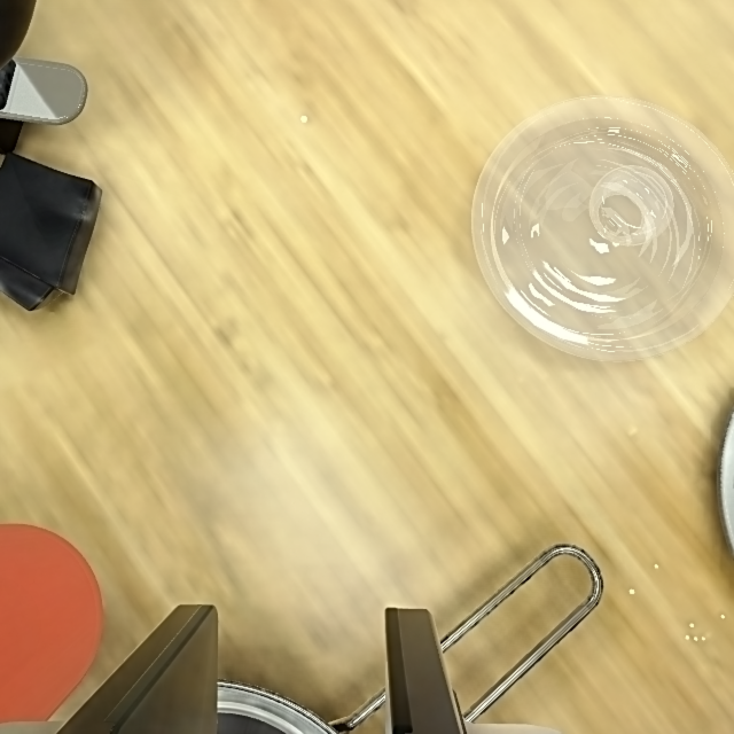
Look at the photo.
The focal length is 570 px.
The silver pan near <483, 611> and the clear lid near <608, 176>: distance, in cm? Around 13.5 cm.
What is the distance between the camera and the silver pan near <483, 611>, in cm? 16.4 cm, roughly.
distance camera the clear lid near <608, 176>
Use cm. It's 17.4 cm away.
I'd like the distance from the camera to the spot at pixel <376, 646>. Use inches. Somewhere near 7.2 in.
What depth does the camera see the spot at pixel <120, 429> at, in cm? The depth is 19.1 cm.
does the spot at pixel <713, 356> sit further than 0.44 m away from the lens no
